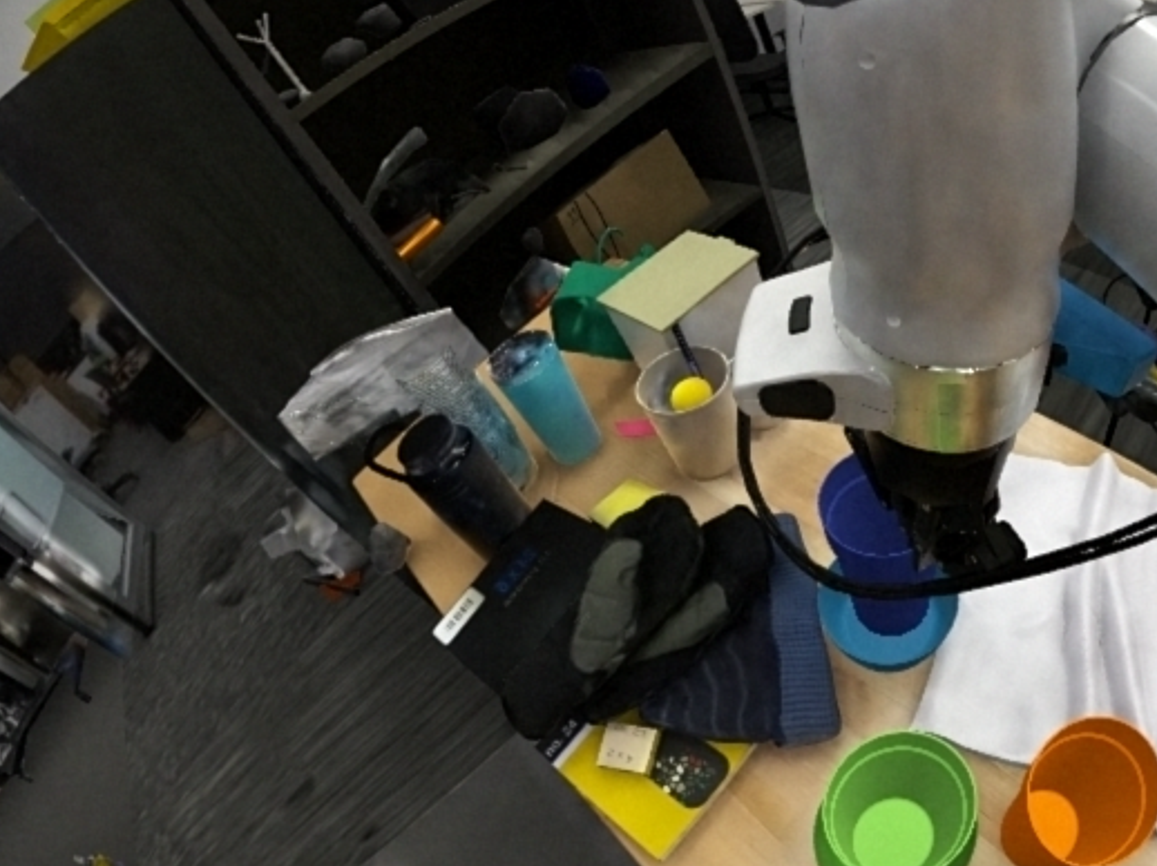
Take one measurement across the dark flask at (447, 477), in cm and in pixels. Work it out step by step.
True size ≈ 8.7 cm
Edge pixels: (425, 504), (478, 440)
Apparent size = √((478 - 425)² + (504 - 440)²) = 83 px
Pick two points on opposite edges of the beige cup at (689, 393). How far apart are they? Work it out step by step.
True size ≈ 14.2 cm
Edge pixels: (665, 353), (734, 466)
Apparent size = √((734 - 665)² + (466 - 353)²) = 132 px
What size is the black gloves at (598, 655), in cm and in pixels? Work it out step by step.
True size ≈ 27.0 cm
Edge pixels: (527, 739), (721, 513)
Apparent size = √((721 - 527)² + (739 - 513)²) = 298 px
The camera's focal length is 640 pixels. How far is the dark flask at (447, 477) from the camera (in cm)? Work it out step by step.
Distance = focal length · true size / apparent size = 640 · 8.7 / 83 = 67.1 cm
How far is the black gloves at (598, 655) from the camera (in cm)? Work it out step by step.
Distance = focal length · true size / apparent size = 640 · 27.0 / 298 = 58.0 cm
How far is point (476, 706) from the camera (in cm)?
191.5
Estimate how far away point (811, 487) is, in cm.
63.0
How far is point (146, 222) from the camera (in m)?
0.760
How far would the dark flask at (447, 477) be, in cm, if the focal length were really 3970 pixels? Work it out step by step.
Distance = focal length · true size / apparent size = 3970 · 8.7 / 83 = 416.1 cm
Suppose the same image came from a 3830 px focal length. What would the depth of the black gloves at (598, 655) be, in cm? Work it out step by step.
Distance = focal length · true size / apparent size = 3830 · 27.0 / 298 = 347.0 cm
